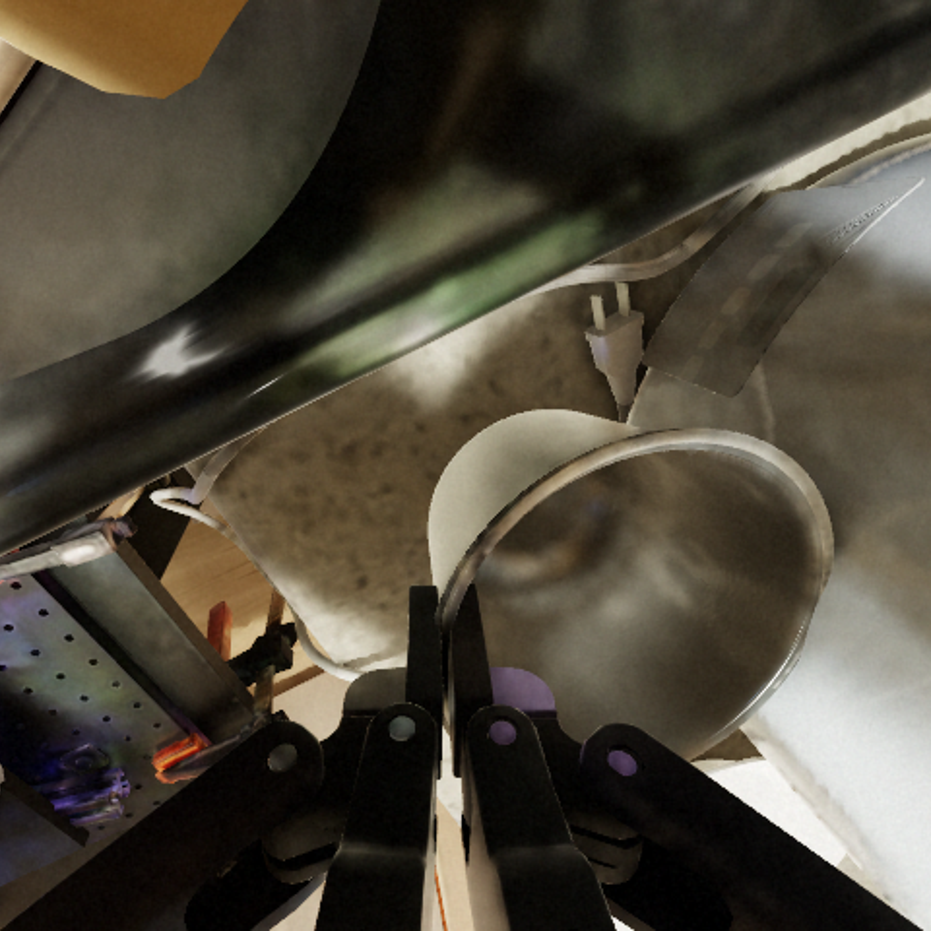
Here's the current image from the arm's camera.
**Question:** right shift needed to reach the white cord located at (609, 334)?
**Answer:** yep

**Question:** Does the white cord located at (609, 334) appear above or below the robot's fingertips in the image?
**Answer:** above

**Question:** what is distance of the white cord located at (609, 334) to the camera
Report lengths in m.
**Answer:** 0.206 meters

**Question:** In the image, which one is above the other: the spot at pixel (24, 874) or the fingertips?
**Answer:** the fingertips

